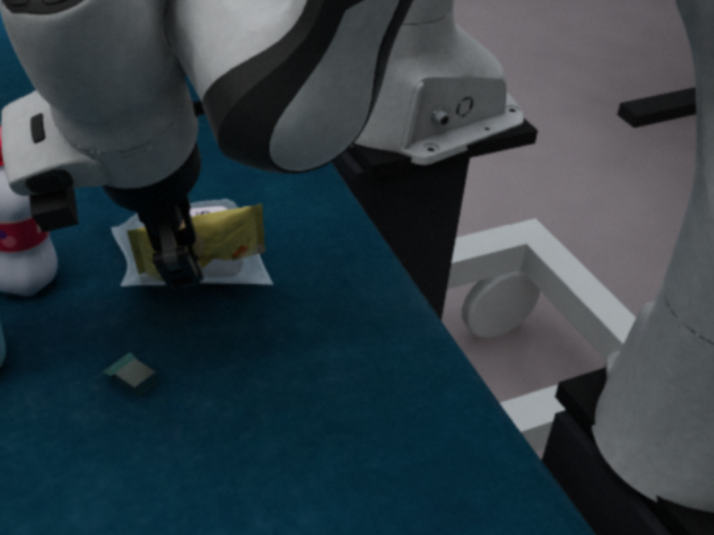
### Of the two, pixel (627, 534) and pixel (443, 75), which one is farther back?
pixel (443, 75)

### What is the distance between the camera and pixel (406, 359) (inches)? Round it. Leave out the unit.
33

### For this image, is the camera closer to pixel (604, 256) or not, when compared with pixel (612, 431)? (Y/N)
N

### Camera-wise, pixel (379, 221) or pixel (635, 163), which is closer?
pixel (379, 221)

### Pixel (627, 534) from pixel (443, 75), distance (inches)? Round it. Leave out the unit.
19

